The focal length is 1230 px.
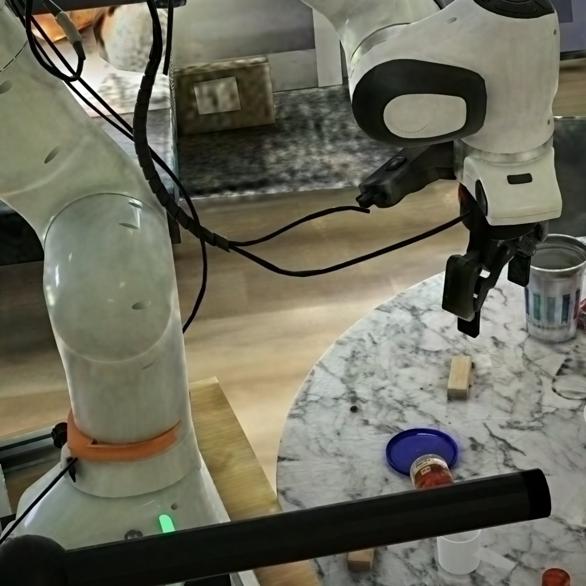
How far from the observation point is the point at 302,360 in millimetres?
2989

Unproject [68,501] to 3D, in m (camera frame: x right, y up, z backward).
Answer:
(-0.211, -0.196, -1.156)

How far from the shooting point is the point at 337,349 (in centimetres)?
169.6

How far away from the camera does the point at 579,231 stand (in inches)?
91.14

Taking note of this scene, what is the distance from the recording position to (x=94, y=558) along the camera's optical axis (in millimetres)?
661

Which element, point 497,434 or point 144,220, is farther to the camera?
point 497,434

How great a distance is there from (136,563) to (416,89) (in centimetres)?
49.6

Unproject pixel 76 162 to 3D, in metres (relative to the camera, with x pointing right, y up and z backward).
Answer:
(-0.181, 0.110, -1.029)

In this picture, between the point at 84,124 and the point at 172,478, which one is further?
the point at 172,478

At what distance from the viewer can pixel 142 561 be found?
2.168ft

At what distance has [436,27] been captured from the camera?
3.310 ft

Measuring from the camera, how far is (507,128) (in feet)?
3.428

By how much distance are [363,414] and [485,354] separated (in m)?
0.205

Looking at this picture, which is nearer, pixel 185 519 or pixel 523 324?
pixel 185 519

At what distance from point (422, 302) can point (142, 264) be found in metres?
0.865

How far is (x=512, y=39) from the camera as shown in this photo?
99.0cm

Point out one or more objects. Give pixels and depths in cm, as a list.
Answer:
- small jar (424, 471): 139.9 cm
- wooden block (453, 389): 157.2 cm

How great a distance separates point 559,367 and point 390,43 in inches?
28.56
